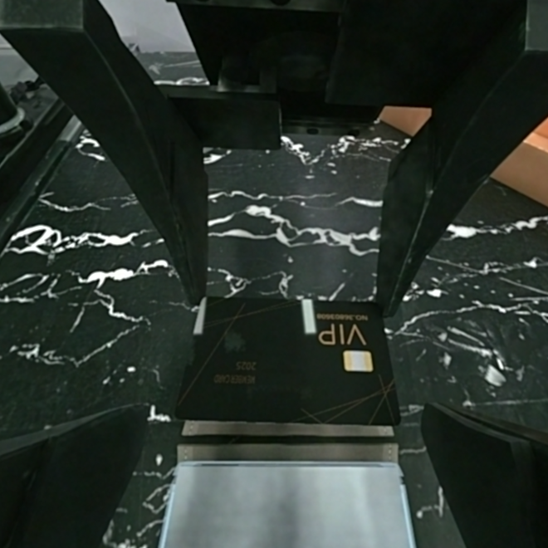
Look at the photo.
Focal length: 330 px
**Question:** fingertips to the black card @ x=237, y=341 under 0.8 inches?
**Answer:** No

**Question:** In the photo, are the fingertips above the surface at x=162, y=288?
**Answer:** No

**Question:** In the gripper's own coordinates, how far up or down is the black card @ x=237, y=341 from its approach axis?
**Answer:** 0.5 inches down

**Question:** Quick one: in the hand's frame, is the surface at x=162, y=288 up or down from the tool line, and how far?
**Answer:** 1.4 inches down

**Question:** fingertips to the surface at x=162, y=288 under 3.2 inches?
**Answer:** No

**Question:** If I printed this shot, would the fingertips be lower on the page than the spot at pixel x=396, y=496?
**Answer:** No

